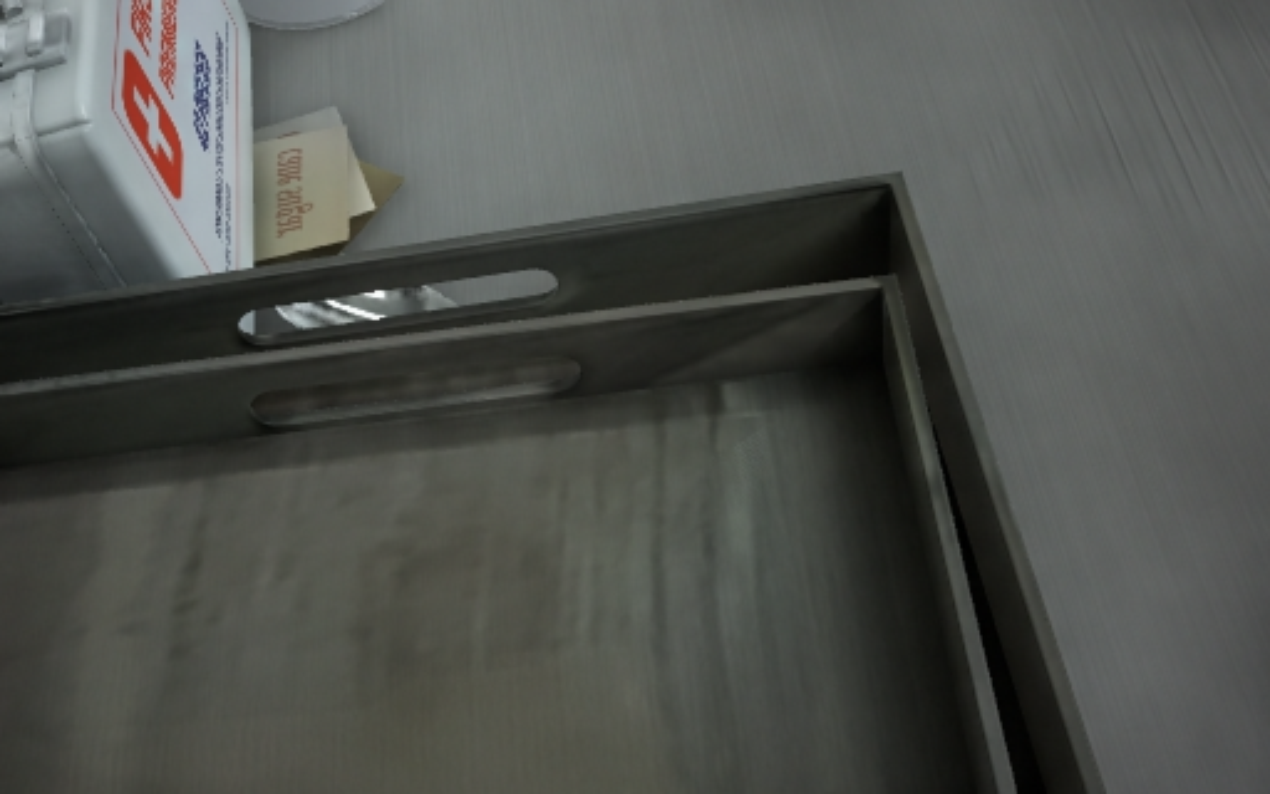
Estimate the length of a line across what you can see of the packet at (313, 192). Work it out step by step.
Physical span ≈ 3.5 cm
Edges: (253, 194), (347, 192)
Span in pixels = √((347 − 253)² + (194 − 192)²) = 94 px
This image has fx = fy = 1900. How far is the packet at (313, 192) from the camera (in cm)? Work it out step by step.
Depth = focal length × physical span / span in pixels = 1900 × 3.5 / 94 = 70.7 cm
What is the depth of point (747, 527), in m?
0.51
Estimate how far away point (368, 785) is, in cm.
46.5
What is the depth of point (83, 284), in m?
0.56
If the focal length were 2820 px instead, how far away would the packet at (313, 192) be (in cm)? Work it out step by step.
Depth = focal length × physical span / span in pixels = 2820 × 3.5 / 94 = 105.0 cm
